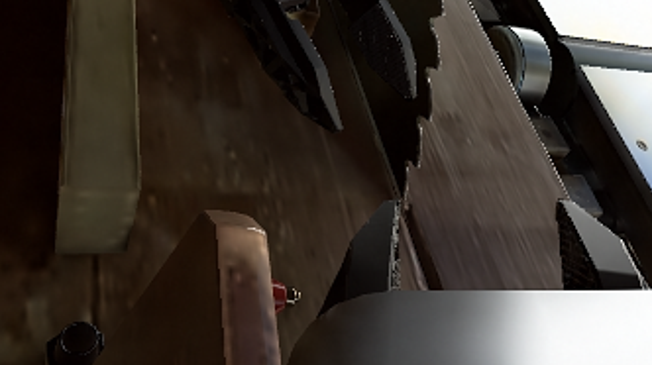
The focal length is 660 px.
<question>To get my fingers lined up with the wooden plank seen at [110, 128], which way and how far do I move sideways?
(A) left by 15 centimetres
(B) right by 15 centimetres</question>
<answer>A</answer>
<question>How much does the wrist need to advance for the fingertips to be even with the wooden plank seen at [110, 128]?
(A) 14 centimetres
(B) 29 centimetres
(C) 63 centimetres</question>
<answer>A</answer>
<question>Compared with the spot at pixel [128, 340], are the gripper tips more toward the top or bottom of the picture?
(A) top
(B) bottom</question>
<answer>A</answer>
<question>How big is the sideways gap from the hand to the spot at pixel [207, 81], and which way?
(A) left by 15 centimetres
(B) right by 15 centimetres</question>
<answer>A</answer>
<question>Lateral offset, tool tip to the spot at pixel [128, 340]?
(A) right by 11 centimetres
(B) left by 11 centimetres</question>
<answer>B</answer>
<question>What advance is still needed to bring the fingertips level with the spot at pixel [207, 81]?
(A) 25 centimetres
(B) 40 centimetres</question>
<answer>A</answer>
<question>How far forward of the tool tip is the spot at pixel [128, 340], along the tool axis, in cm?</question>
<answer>2 centimetres</answer>
